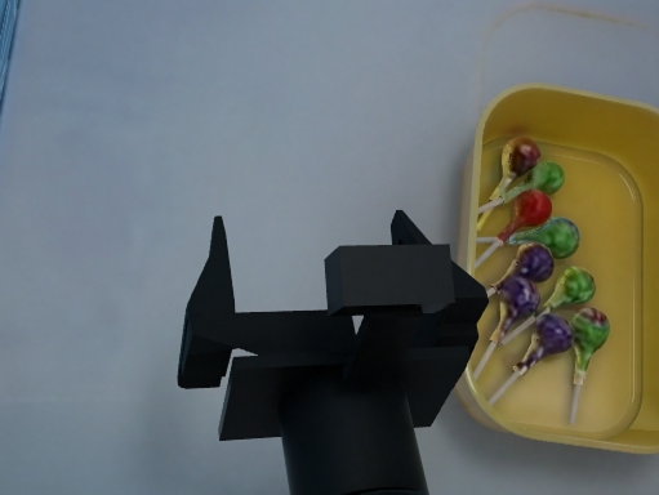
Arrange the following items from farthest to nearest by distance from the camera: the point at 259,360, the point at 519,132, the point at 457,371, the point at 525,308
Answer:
the point at 519,132 > the point at 525,308 > the point at 457,371 > the point at 259,360

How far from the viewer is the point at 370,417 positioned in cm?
39.5

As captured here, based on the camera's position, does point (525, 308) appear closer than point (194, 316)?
No

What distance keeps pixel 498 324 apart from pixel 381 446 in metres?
0.292

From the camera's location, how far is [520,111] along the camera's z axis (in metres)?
0.683

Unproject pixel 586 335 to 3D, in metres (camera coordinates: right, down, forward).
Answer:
(0.174, 0.060, 0.660)

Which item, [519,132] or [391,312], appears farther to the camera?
[519,132]

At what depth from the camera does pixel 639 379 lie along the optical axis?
679mm

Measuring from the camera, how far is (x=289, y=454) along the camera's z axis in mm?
403

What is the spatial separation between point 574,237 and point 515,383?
0.110 meters

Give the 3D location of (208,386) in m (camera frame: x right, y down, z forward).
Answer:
(-0.057, 0.066, 0.459)

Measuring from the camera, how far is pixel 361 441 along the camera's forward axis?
1.271 ft

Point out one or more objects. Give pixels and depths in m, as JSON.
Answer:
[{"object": "green lollipop", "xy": [559, 230], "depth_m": 0.676}, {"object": "dark red lollipop", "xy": [513, 152], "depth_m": 0.688}, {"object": "purple lollipop", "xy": [548, 334], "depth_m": 0.654}]

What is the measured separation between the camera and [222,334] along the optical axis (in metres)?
0.404

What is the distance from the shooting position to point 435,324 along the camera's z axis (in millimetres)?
449

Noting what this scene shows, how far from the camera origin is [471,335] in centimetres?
44.8

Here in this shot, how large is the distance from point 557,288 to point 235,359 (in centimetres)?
34.4

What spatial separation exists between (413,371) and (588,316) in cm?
28.0
